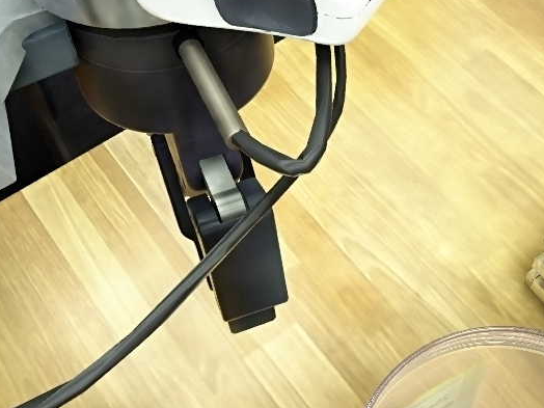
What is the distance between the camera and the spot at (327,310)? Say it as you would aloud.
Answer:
Five hundred fifty-eight millimetres
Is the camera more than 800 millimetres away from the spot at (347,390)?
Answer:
No
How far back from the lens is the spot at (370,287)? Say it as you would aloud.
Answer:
Five hundred sixty-five millimetres
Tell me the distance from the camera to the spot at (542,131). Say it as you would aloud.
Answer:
Six hundred twenty millimetres
